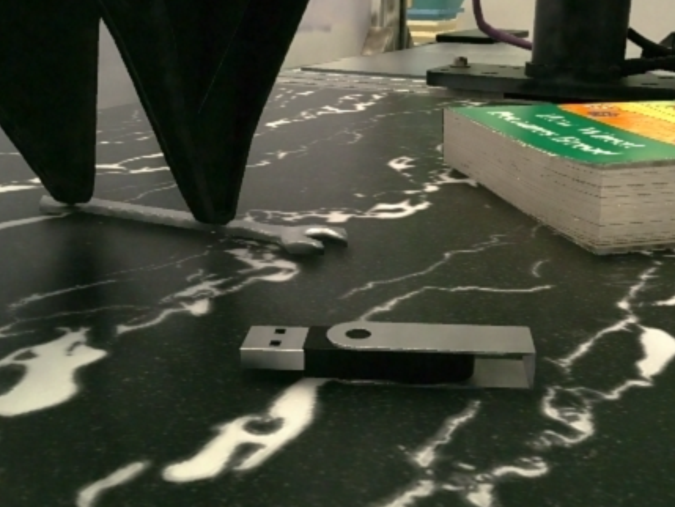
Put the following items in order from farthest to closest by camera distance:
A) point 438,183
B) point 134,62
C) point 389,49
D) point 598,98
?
1. point 389,49
2. point 598,98
3. point 438,183
4. point 134,62

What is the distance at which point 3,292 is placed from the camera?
21.8cm

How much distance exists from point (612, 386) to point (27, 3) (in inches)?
7.60

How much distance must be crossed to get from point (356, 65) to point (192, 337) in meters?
0.595

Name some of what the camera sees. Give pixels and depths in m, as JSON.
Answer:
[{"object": "memory stick", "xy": [406, 344], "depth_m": 0.164}, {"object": "spanner", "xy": [312, 235], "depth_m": 0.254}]

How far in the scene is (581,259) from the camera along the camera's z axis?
24.0cm

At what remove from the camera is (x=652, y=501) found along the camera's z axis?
0.419 feet

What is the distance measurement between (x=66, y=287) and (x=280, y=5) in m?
0.097

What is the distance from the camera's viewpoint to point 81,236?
0.262m

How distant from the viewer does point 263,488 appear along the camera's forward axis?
0.133m

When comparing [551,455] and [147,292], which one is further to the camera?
[147,292]

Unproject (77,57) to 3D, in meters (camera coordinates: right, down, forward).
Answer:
(-0.080, -0.060, 0.268)

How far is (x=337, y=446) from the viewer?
0.475 ft

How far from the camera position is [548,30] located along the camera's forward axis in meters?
0.552

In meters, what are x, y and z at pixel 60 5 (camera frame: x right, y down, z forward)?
(-0.083, -0.074, 0.260)

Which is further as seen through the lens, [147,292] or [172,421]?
[147,292]

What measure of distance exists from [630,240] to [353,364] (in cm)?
11.6

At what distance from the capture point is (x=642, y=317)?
198 millimetres
